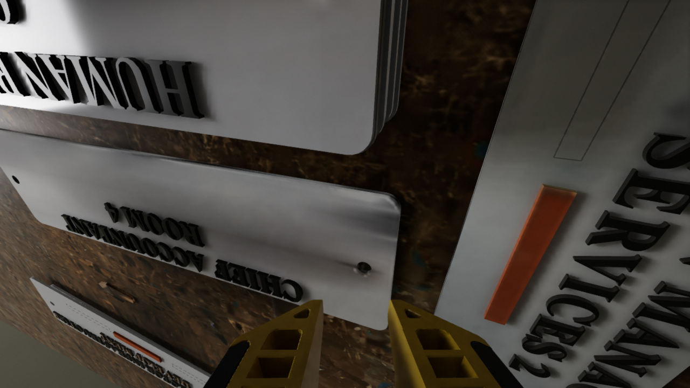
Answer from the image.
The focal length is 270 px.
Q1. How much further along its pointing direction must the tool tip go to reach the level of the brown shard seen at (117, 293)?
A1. 0.186 m

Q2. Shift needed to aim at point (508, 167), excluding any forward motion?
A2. 0.074 m to the right; 0.047 m up

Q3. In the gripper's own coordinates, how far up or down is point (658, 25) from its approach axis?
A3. 0.105 m up

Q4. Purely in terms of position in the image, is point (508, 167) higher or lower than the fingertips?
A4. higher

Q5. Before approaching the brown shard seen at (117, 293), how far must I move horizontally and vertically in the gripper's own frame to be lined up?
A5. 0.324 m to the left; 0.210 m down

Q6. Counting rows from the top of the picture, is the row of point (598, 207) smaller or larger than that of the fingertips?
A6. smaller

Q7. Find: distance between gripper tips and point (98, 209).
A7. 0.318 m

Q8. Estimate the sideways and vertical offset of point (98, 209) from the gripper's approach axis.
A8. 0.265 m to the left; 0.057 m down

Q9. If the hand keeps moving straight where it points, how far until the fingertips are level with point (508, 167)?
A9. 0.043 m

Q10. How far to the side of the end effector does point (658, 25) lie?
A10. 0.103 m to the right

